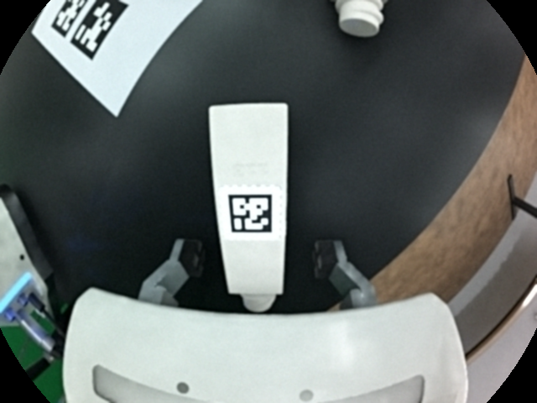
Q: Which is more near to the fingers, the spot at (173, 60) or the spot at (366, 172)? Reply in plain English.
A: Closer one's the spot at (366, 172).
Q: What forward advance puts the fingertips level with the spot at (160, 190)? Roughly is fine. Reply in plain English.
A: 1 inch ahead.
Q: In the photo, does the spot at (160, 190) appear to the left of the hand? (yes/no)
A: Yes.
